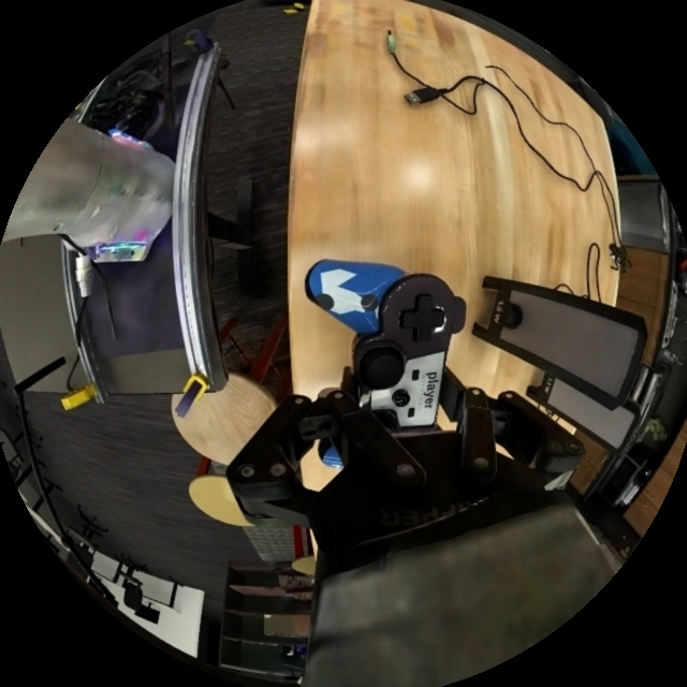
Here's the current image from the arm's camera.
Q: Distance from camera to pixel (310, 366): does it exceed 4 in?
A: yep
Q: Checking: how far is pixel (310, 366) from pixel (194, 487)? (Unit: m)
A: 0.819 m
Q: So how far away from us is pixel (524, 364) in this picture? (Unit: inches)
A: 10.4 in
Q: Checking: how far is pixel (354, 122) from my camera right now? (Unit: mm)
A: 158 mm
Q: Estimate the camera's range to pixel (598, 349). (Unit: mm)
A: 101 mm
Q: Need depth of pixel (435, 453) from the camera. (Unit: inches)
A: 3.1 in
